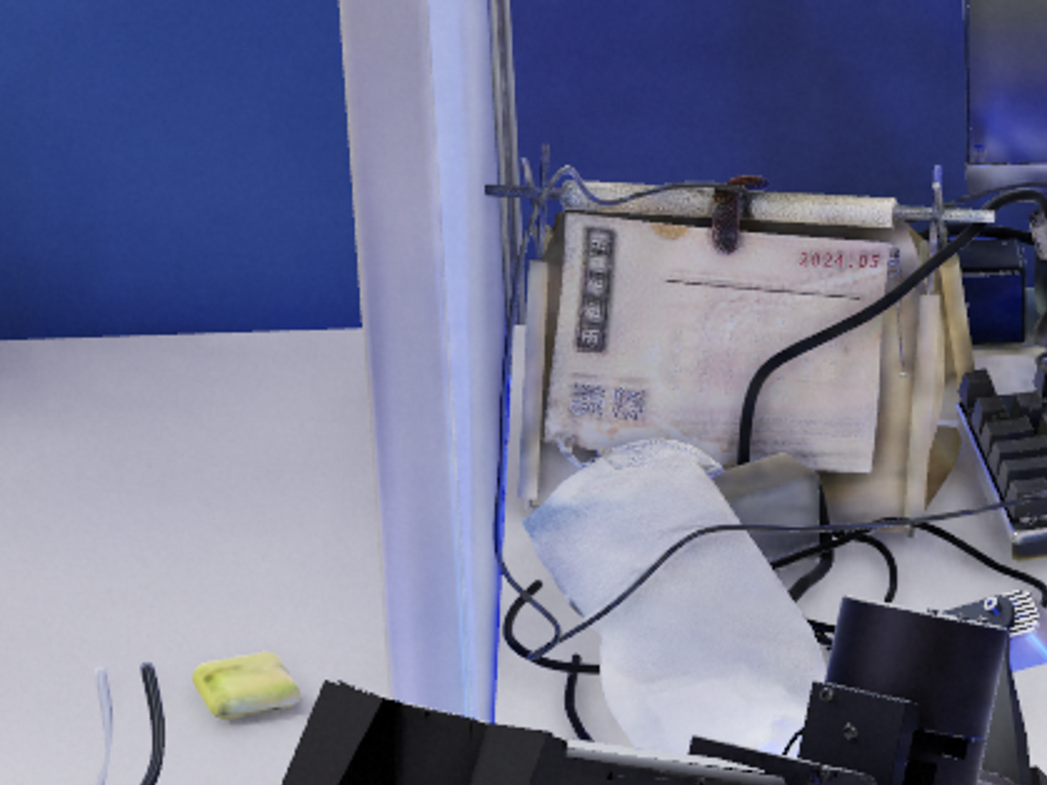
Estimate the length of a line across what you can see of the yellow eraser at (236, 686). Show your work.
Actual size ≈ 4.2 cm
Edge pixels: (200, 694), (292, 675)
Size in pixels = √((292 - 200)² + (694 - 675)²) = 94 px
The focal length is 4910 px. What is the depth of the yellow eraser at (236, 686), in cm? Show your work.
Distance from the camera = focal length × actual size / size in pixels = 4910 × 4.2 / 94 = 219.4 cm
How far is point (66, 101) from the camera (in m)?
2.54
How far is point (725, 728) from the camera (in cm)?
208.6
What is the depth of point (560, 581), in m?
2.23
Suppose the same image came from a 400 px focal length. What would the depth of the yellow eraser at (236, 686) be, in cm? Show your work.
Distance from the camera = focal length × actual size / size in pixels = 400 × 4.2 / 94 = 17.9 cm
